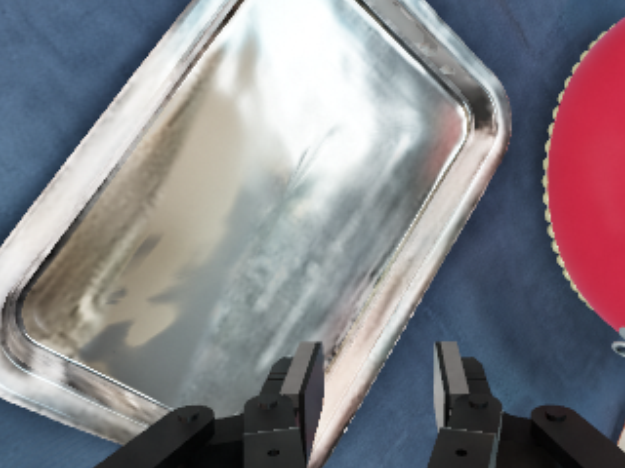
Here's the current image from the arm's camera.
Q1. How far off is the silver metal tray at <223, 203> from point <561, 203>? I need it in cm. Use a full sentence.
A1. Taking depth into account, point <561, 203> and the silver metal tray at <223, 203> are 18.8 centimeters apart.

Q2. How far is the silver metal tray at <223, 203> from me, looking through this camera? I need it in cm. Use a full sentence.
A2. From the viewpoint of this photo, the silver metal tray at <223, 203> is 32.6 centimeters away.

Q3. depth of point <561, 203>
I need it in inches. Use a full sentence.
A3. The distance between the lens and point <561, 203> is 14.7 inches.

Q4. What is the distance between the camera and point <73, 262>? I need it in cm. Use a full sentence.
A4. The estimated depth of point <73, 262> from the camera is 30.1 centimeters.

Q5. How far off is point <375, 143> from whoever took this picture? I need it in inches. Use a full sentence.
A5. The depth of point <375, 143> is 14.0 inches.

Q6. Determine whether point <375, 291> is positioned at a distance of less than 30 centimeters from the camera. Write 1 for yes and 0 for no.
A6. 0

